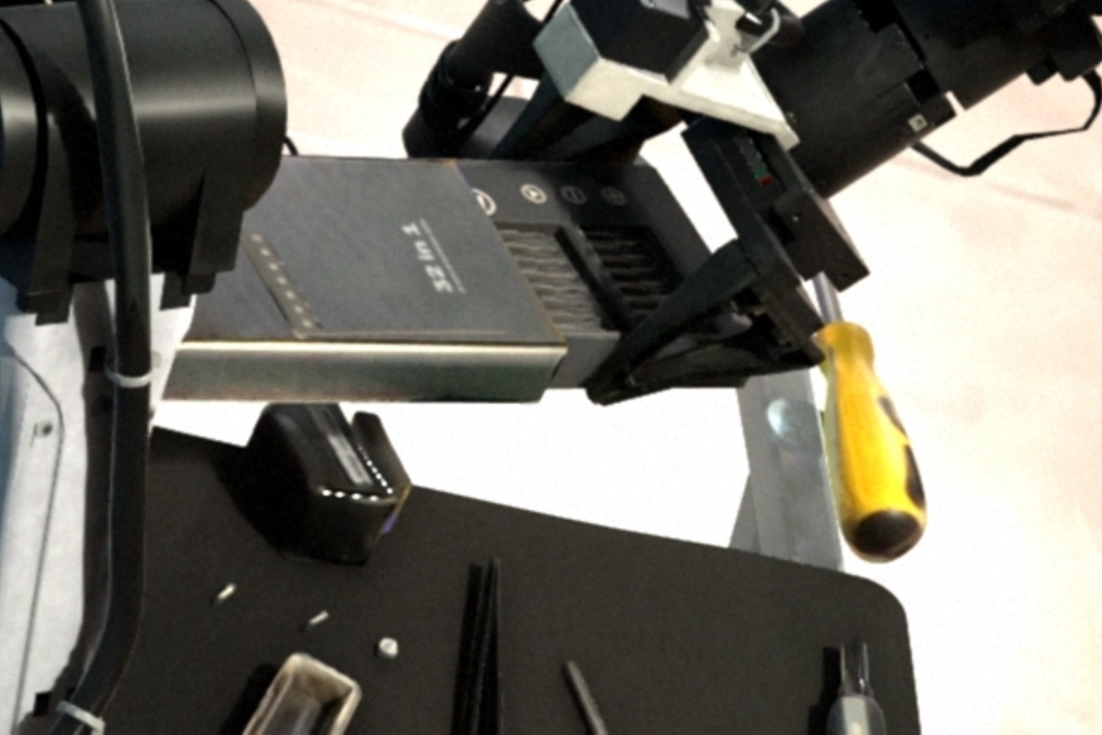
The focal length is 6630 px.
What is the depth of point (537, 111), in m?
2.270
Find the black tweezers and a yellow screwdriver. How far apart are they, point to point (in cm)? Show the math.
Black tweezers: pixel (483, 638), depth ≈ 223.4 cm
Yellow screwdriver: pixel (863, 478), depth ≈ 234.8 cm
Offset in the image plane ≈ 13.9 cm
Depth offset = 234.8 - 223.4 = 11.4 cm
Distance = √(offset in the image plane² + depth offset²) = √(13.9² + 11.4²) = 18.0 cm
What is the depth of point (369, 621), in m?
2.232
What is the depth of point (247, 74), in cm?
176.2
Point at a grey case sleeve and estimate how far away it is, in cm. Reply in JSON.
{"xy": [328, 207], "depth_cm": 220.5}
